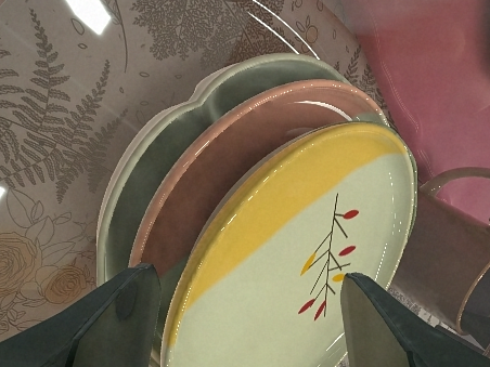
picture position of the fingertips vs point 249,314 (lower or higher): higher
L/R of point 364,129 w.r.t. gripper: right
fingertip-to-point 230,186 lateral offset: 1.3 cm to the left
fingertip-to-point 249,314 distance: 20.8 cm
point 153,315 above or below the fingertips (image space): below
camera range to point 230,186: 33.7 cm
